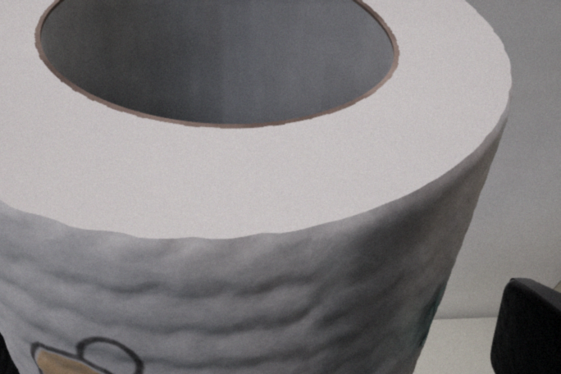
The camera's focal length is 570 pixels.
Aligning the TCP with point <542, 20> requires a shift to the right.
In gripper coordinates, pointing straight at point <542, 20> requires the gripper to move up.
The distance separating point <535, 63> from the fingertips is 39.7 cm.
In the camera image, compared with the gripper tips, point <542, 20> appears higher.
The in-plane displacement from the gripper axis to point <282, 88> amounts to 0.3 cm to the right and 4.8 cm up.
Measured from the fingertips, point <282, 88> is 4.9 cm away.
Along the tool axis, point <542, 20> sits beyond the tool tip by 31.5 cm.
